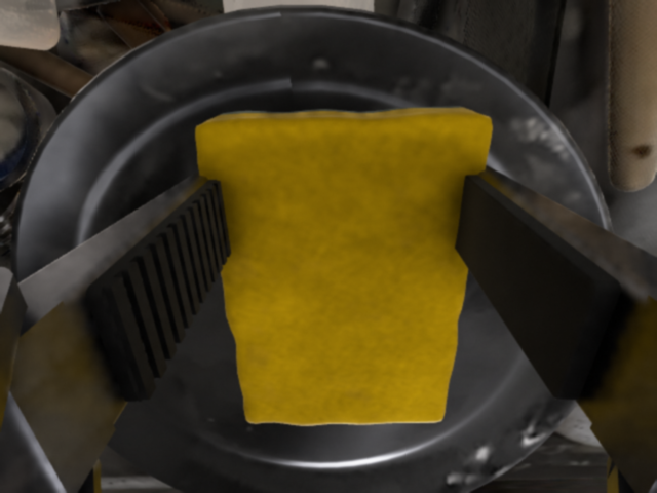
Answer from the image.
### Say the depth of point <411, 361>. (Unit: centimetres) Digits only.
11.6

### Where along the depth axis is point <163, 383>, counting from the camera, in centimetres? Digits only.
20.1

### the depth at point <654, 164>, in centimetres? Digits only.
13.6

